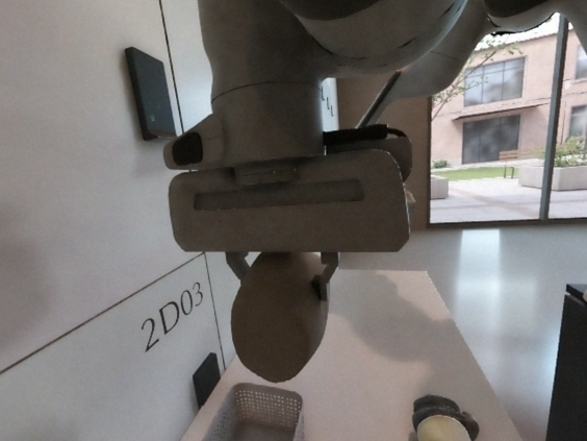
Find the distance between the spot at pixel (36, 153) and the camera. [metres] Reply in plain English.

0.186 meters from the camera.

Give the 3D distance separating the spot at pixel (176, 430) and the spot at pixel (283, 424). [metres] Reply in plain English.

Estimated: 0.145 meters.

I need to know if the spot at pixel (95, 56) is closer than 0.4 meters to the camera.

yes

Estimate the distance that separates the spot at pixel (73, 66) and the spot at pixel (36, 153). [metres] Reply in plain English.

It's about 0.094 meters.

